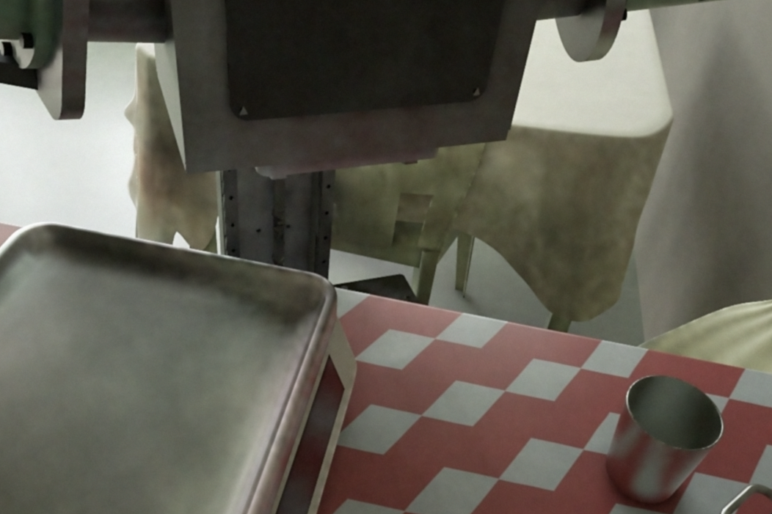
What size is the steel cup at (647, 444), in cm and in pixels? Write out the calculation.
True size ~ 9.4 cm
Opposite edges: (613, 483), (697, 388)
Size in pixels = sqrt((697 - 613)**2 + (483 - 388)**2) = 127 px
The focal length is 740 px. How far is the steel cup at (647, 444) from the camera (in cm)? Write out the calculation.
Distance = focal length * true size / size in pixels = 740 * 9.4 / 127 = 54.8 cm
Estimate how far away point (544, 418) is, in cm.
60.6
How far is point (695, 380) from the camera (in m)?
0.65
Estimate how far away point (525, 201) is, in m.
1.21
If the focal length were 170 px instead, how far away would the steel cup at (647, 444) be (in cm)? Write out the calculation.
Distance = focal length * true size / size in pixels = 170 * 9.4 / 127 = 12.6 cm
